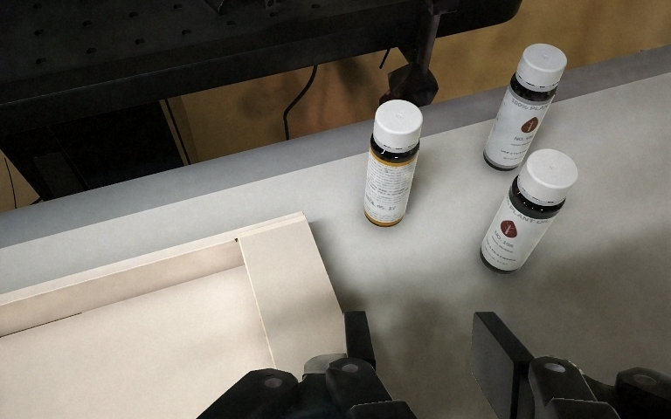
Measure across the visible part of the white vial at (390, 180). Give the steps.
Real span ≈ 2.3 cm
Opposite edges: (366, 177), (411, 184)
Span in pixels = √((411 - 366)² + (184 - 177)²) = 46 px
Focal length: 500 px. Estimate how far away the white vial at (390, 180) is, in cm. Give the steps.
Distance = focal length · real span / span in pixels = 500 · 2.3 / 46 = 25.0 cm
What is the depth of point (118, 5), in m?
0.344
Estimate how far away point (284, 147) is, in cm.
32.8
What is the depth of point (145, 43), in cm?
32.2
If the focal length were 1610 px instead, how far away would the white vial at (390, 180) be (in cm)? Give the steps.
Distance = focal length · real span / span in pixels = 1610 · 2.3 / 46 = 80.5 cm
